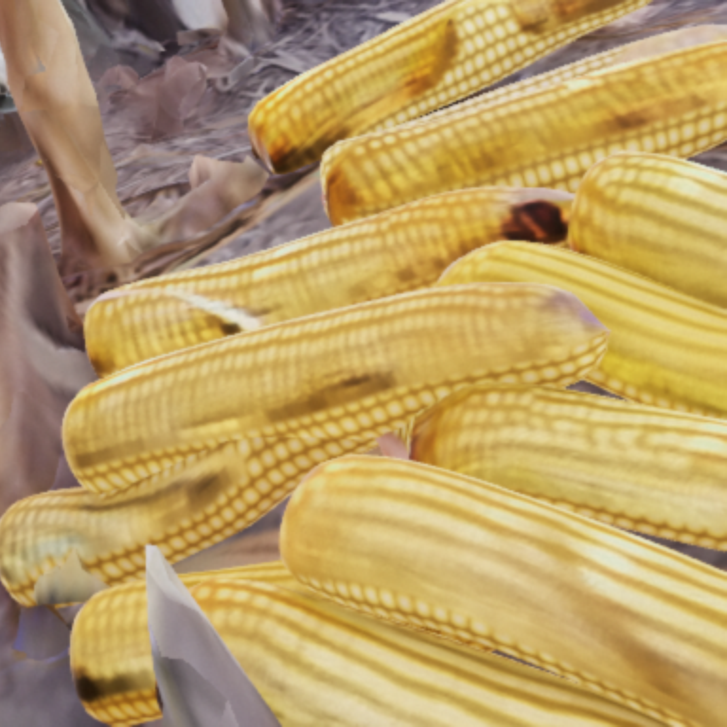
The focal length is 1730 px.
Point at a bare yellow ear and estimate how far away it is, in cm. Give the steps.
Location: (347, 368)
Endpoints: (318, 312), (347, 438)
Apparent span = √((347 - 318)² + (438 - 312)²) = 129 px
True span ≈ 4.9 cm
Depth = focal length · true span / apparent span = 1730 · 4.9 / 129 = 65.7 cm
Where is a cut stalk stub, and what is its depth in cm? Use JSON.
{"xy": [17, 21], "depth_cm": 81.9}
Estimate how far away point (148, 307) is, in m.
0.74
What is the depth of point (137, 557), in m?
0.68
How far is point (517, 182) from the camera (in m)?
0.74
